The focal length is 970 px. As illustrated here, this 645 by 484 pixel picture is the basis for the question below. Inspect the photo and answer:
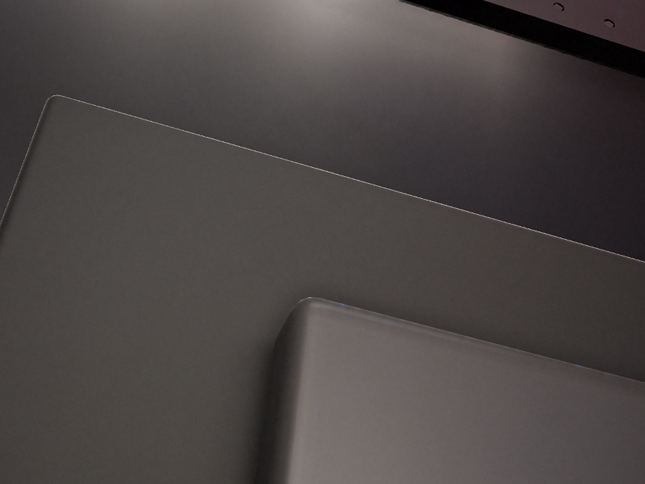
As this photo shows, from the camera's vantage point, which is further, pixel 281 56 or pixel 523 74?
pixel 523 74

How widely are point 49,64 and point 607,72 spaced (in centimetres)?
24.9

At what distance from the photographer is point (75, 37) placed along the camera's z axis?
35.5cm

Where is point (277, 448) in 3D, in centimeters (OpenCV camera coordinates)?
(-0.8, 3.6, 16.9)

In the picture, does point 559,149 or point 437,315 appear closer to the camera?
point 437,315

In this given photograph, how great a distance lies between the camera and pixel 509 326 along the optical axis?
225mm

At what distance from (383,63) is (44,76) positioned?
138 mm

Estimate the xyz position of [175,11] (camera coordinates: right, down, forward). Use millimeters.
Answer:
(-58, -91, 379)

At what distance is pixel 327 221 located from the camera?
22.5 centimetres

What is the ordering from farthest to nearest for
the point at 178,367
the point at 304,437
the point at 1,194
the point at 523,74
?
the point at 523,74
the point at 1,194
the point at 178,367
the point at 304,437

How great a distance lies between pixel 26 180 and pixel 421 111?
8.47 inches

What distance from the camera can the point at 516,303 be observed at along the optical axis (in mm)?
229

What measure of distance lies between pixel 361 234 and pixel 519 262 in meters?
0.04

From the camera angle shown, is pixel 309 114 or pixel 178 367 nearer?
pixel 178 367

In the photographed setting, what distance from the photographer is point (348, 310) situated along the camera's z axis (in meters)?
0.19

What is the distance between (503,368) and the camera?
19.1cm

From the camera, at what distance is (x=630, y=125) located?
427 millimetres

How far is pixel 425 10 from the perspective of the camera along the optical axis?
42.8 centimetres

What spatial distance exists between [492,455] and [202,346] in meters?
0.06

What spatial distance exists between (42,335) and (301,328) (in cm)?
5.1

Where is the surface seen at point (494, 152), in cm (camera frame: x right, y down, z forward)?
(6.9, -3.6, 39.0)

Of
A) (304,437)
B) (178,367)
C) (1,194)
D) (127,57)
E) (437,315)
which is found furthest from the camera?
(127,57)

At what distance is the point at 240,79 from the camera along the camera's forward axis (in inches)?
14.53
